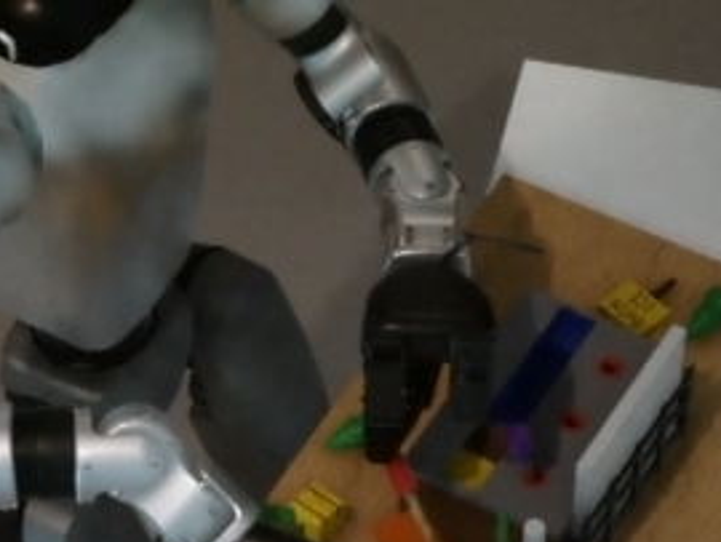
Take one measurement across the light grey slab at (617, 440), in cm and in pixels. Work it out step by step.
True size ~ 14.8 cm
Edge pixels: (574, 508), (686, 333)
Size in pixels = sqrt((686 - 574)**2 + (508 - 333)**2) = 208 px
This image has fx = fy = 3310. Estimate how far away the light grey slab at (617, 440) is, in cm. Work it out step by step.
Distance = focal length * true size / size in pixels = 3310 * 14.8 / 208 = 235.5 cm
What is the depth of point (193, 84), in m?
2.223
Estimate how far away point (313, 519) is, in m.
2.302
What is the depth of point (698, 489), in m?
2.344
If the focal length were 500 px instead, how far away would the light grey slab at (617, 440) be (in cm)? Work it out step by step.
Distance = focal length * true size / size in pixels = 500 * 14.8 / 208 = 35.6 cm
